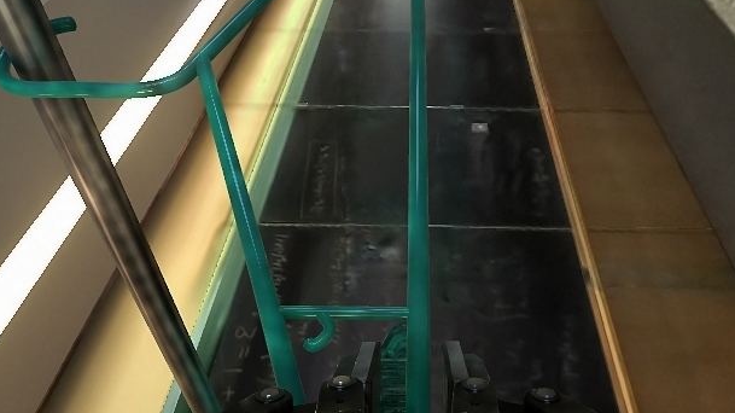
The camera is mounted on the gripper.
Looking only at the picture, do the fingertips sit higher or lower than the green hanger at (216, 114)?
In the picture, the fingertips appear lower than the green hanger at (216, 114).
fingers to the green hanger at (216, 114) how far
Roughly 15.7 cm.
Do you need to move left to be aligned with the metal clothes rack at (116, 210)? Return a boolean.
True
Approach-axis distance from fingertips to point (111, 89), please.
About 9.3 cm.
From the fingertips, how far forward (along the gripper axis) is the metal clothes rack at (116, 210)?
Roughly 17.0 cm ahead of the tips.
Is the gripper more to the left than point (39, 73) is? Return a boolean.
False
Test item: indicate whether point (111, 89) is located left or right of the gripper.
Looks like left.
